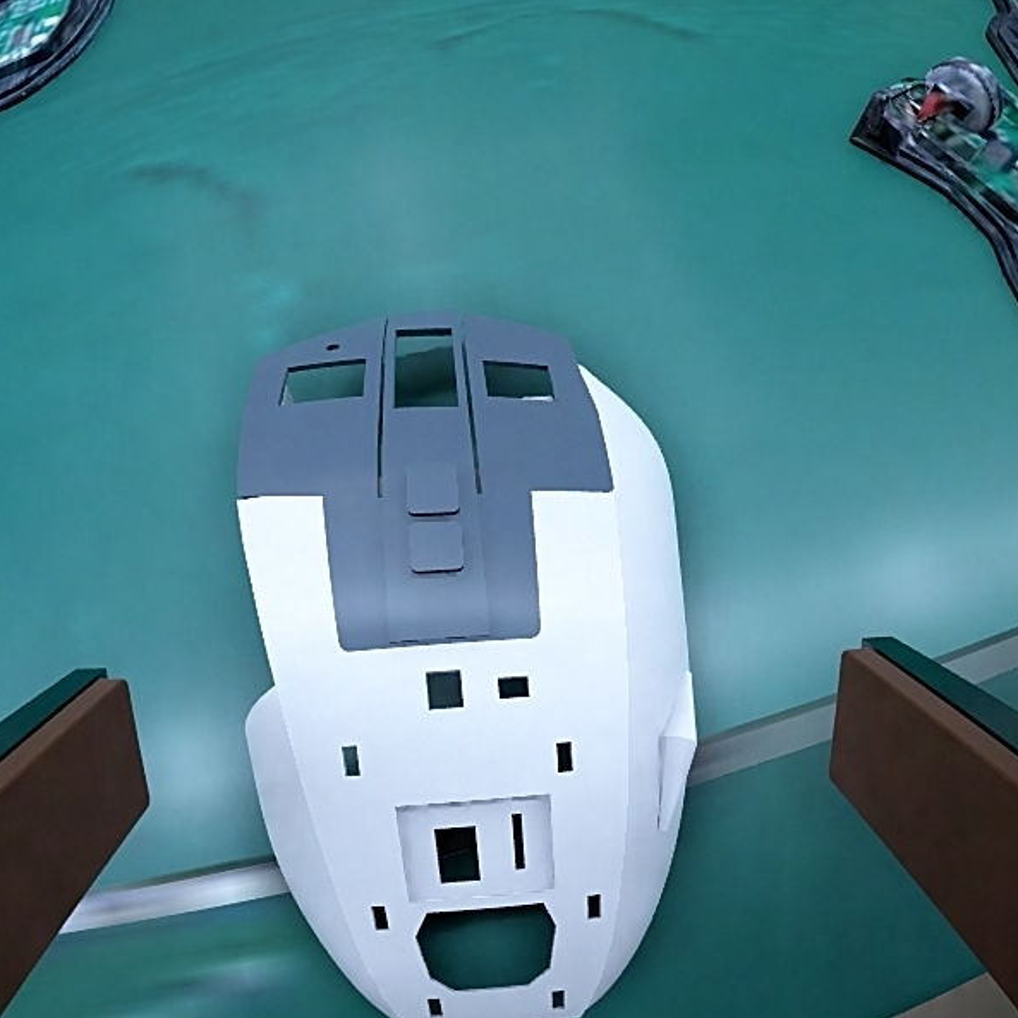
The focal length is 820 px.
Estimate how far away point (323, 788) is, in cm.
9.4
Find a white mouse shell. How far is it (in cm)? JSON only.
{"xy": [560, 606], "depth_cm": 9.5}
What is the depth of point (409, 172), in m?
0.154
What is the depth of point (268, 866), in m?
0.114
